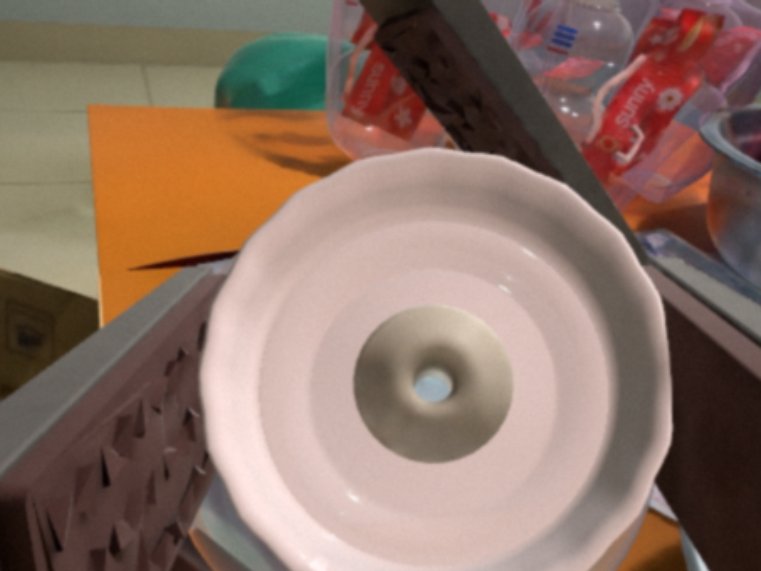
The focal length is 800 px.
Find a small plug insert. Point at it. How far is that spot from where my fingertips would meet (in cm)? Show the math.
Where the fingertips would meet: pixel (428, 345), depth ≈ 9.8 cm
Small plug insert: pixel (466, 365), depth ≈ 8.4 cm
Forward = object depth - fingertip depth = 8.4 - 9.8 = -1.4 cm
Right of the fingertips ≈ 0.3 cm
Down from the fingertips ≈ 0.2 cm
Total distance = sqrt(forward^2 + right^2 + down^2) = sqrt((-1.4)^2 + 0.3^2 + 0.2^2) = 1.4 cm
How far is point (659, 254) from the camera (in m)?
0.52
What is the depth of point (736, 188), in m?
0.49
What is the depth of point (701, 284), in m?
0.08
